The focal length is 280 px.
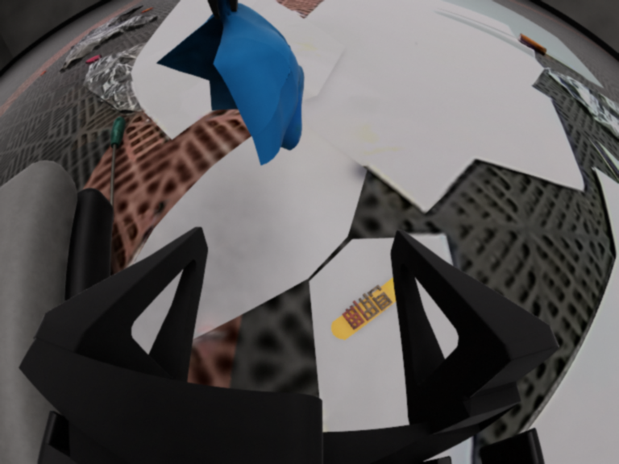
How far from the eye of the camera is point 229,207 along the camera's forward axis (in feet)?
1.219

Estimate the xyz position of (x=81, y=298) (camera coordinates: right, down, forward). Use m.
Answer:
(-0.060, 0.018, 0.055)

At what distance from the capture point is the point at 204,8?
66.6cm

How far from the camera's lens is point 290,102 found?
174 millimetres

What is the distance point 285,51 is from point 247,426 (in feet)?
0.666

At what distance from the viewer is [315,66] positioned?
0.526 metres

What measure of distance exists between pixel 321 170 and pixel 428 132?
0.693 ft

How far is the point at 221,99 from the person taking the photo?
9.73 inches

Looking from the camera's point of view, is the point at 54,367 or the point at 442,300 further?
the point at 442,300

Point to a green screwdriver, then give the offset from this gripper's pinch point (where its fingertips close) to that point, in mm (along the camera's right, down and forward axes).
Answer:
[120, 132], offset (-389, -210, 341)

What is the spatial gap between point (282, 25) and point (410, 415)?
0.937 m

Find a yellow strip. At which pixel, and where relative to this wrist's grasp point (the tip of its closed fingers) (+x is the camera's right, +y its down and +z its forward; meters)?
(385, 294), offset (0.091, 0.067, 0.182)

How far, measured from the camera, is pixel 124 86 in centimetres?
59.2

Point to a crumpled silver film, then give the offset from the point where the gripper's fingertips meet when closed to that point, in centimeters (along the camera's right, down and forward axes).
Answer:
[592, 102], offset (104.2, -47.7, 43.1)

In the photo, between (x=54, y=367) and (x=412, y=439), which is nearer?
(x=54, y=367)

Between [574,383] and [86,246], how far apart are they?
63.3 centimetres

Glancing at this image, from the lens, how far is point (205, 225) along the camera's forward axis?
0.358 metres

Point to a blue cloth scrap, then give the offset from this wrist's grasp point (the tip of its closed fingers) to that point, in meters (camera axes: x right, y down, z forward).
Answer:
[224,47], offset (-0.046, -0.114, 0.018)

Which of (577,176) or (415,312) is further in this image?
(577,176)

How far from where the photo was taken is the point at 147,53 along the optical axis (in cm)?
65.5

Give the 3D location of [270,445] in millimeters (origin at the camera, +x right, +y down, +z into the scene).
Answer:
(-6, 32, 33)
